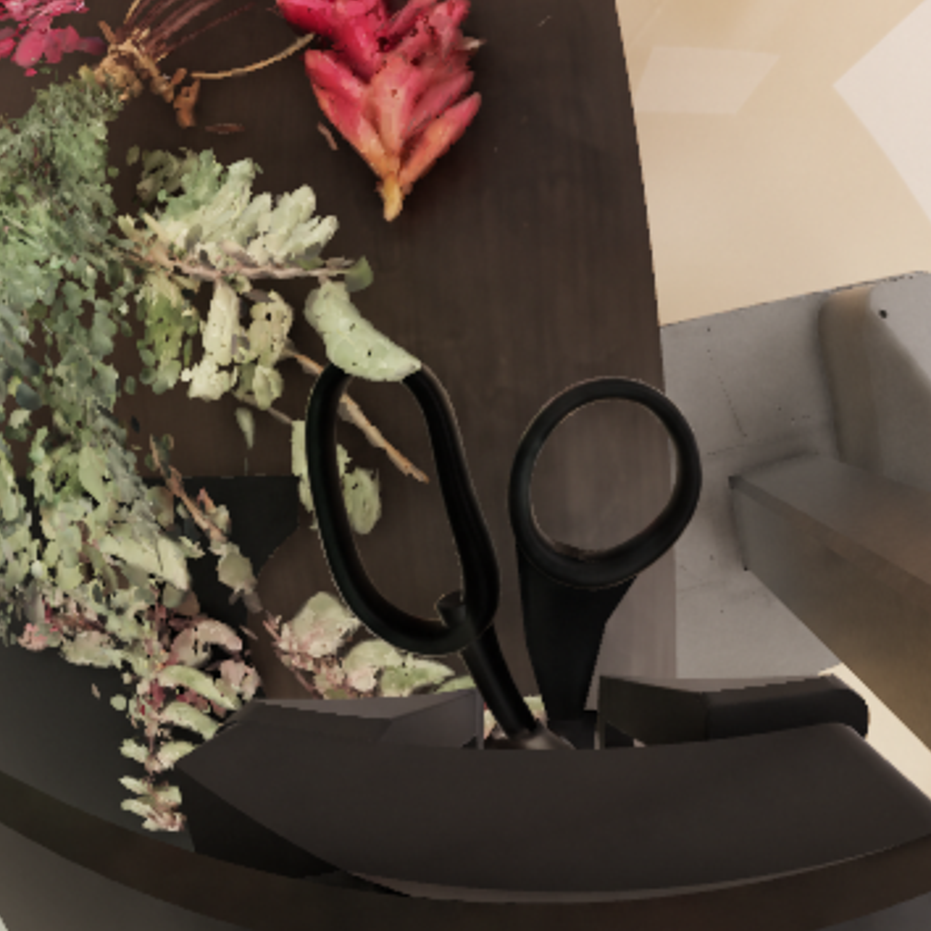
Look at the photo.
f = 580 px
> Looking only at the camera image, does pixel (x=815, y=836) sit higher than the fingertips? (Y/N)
N.
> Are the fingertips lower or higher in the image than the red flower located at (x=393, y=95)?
Lower.
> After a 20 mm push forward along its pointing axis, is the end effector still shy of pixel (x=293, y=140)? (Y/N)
Y.
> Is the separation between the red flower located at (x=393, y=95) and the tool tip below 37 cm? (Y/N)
Y.
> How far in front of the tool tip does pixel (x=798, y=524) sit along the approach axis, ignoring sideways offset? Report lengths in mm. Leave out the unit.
339
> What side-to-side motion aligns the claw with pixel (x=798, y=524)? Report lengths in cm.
22.4 right
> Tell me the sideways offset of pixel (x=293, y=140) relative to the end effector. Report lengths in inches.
3.2 left
